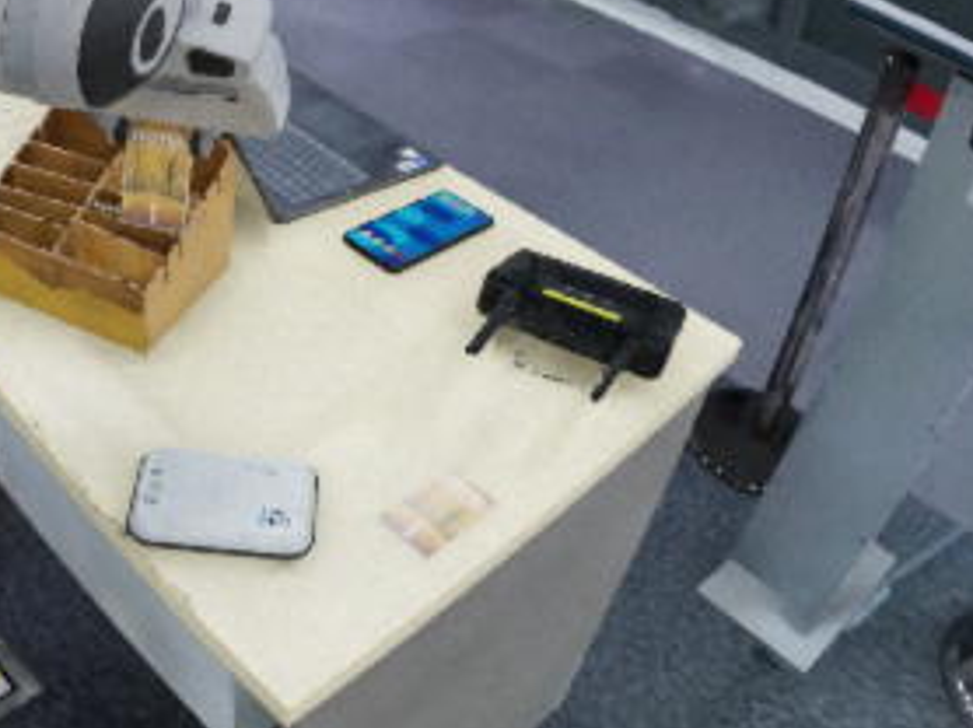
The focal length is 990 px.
Measure the card reader at (x=267, y=491) for me, longest side. Give it in cm. No need to be exact. Return JSON.
Answer: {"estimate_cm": 13}
which is deeper the brown card at (x=418, y=523) or the smartphone at (x=404, y=229)
Return JSON.
Answer: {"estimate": "smartphone"}
If I'm looking through this camera, how far away is the card at (x=169, y=162)? Give it in cm. No need to be exact. Return JSON.
Answer: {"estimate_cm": 75}
